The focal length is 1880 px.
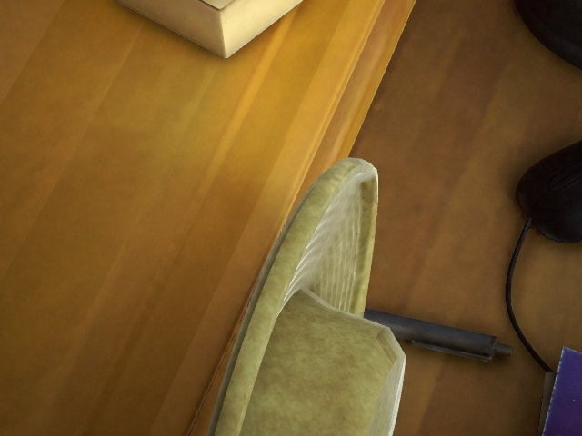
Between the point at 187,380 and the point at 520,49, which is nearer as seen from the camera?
the point at 187,380

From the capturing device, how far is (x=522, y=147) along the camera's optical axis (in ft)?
3.721

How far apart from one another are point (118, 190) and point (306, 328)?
4.27 inches

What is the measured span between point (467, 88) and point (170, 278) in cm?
64.6

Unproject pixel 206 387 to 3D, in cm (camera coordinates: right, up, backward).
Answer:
(-2.3, -4.7, -52.6)

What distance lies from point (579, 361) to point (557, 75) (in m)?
0.256

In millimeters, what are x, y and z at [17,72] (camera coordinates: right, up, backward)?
(-86, 46, -596)

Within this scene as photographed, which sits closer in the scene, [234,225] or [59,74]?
[234,225]

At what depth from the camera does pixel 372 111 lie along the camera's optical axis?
3.791 ft

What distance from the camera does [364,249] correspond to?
0.535 m

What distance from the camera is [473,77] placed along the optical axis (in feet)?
3.846

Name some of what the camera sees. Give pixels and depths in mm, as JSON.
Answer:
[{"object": "black usb cable", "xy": [526, 343], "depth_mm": 1037}, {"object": "straw hat", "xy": [305, 340], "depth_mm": 475}, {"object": "pen", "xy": [443, 335], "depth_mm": 1031}]

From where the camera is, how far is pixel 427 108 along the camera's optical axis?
45.51 inches

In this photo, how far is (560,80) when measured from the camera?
46.04 inches

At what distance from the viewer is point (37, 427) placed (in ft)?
1.674

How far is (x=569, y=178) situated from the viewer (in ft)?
3.542

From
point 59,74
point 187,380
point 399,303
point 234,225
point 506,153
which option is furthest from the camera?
point 506,153

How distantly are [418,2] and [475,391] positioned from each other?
30.5 cm
